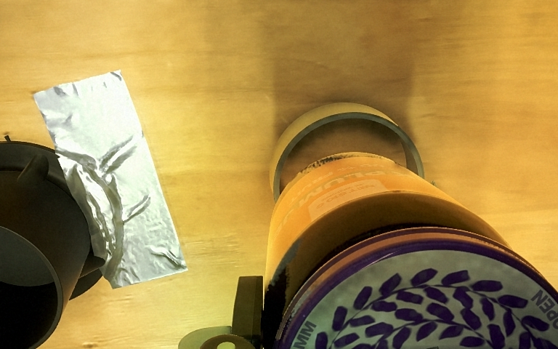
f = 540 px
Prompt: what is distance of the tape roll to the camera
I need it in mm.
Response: 288 mm.

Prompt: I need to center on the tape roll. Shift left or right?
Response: Left.

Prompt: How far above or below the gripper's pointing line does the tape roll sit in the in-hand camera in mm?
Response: Up 38 mm.

